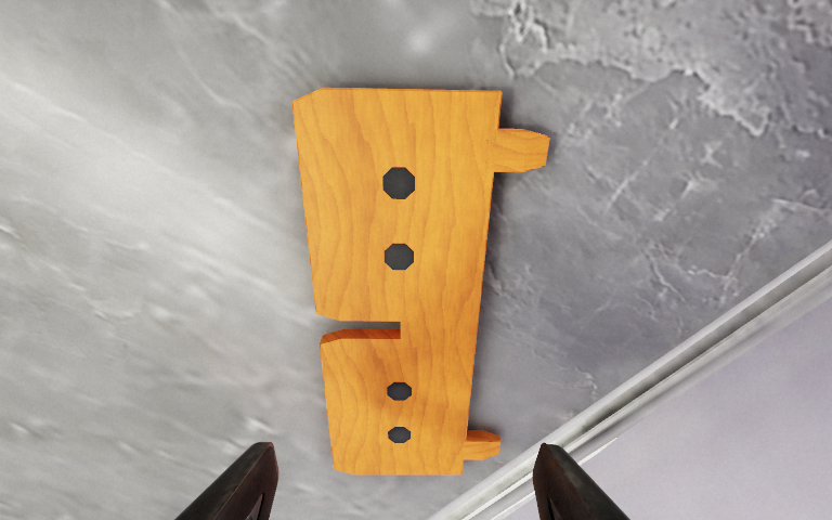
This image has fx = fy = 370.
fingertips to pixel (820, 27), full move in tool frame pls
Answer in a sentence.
It's 3.7 inches to the right, 4.0 inches up and 1.3 inches forward.

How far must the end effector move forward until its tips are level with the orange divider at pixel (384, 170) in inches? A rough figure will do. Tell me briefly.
1 inch.

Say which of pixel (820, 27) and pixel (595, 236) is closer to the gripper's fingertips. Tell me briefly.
Looks like pixel (595, 236).

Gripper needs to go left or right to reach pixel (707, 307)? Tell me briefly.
Easy: right.

